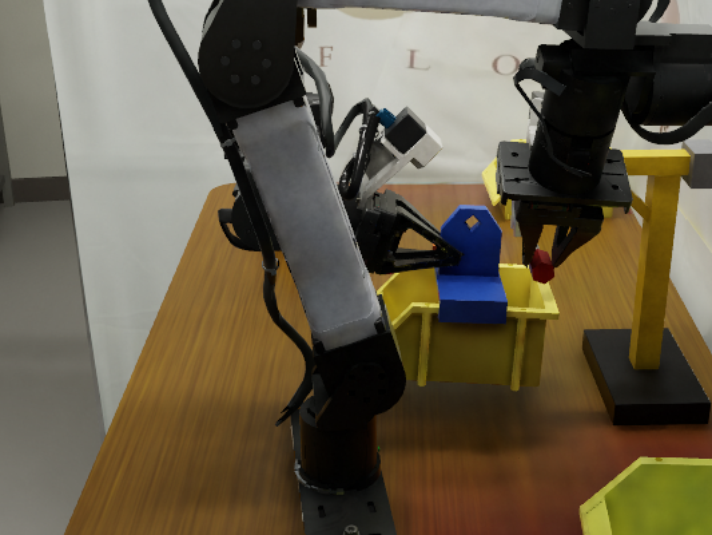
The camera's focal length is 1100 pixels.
> Check which of the yellow stand at (635, 360) and the spot at (90, 456) is farther from the camera.
the spot at (90, 456)
> What is the distance between the blue bracket at (465, 293) and the yellow stand at (635, 360), measured point to point? I need it in centimeters.
20.5 cm
> Could you figure out which of the spot at (434, 389) and the spot at (657, 44) is farther away?
the spot at (434, 389)
> Determine whether the spot at (400, 300) is positioned at a distance of less than 60 cm from the camera. True or false?
false
